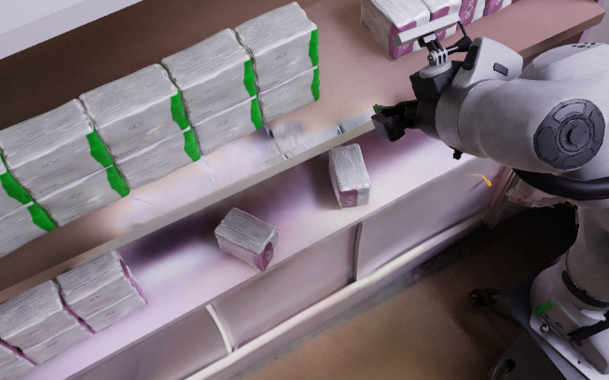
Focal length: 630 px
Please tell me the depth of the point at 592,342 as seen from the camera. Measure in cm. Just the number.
99.8

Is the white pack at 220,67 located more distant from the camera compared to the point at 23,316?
no

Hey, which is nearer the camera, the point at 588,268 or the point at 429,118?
point at 429,118

